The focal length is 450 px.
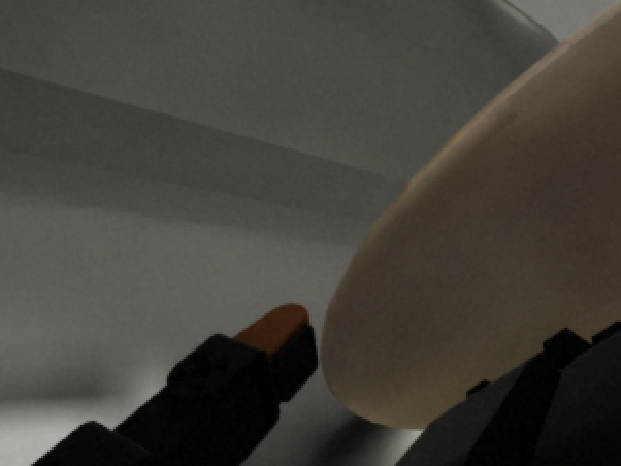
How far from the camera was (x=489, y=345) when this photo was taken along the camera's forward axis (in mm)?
185

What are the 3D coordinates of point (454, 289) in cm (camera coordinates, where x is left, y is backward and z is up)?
(-4.8, -13.3, -1.8)

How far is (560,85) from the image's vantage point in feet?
0.224

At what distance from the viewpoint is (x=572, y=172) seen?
95 millimetres

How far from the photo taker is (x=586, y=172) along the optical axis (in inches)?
3.80

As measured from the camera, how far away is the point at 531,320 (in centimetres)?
18.1

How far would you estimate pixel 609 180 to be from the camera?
0.104 meters

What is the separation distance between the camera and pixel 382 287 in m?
0.115

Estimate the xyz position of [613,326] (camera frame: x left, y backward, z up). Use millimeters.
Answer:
(-46, -58, -14)

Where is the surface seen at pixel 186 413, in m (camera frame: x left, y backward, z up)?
(0.031, -0.136, -0.052)

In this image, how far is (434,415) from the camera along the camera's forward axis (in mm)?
222

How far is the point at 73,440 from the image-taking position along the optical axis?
12.7cm
